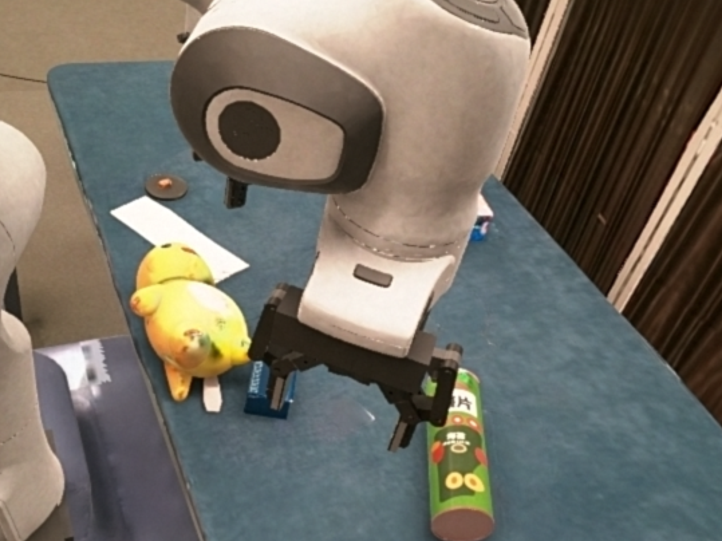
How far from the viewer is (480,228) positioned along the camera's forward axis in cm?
130.1

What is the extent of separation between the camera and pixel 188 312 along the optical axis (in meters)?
0.936

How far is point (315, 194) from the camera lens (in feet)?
4.369

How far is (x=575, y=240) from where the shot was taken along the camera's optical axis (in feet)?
5.935

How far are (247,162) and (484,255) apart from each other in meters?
0.922

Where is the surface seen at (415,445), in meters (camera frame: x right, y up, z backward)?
(0.067, -0.213, -0.982)

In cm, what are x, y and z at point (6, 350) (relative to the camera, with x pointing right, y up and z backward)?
(-28.0, -6.3, -63.5)

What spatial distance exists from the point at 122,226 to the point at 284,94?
85.9cm

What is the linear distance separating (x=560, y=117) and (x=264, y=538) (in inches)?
51.21

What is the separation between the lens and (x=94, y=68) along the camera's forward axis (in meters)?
1.498

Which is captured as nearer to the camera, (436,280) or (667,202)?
(436,280)

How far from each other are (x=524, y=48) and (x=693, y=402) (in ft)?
2.894

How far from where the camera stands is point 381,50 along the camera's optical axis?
38.4 centimetres

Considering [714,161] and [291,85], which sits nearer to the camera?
[291,85]

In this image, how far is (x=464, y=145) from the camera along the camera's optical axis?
0.404 m

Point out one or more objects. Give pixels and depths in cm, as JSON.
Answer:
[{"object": "yellow plush toy", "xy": [214, 326], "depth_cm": 94.0}, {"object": "green can", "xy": [464, 520], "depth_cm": 86.2}]

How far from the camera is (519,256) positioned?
4.295 feet

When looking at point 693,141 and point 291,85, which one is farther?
point 693,141
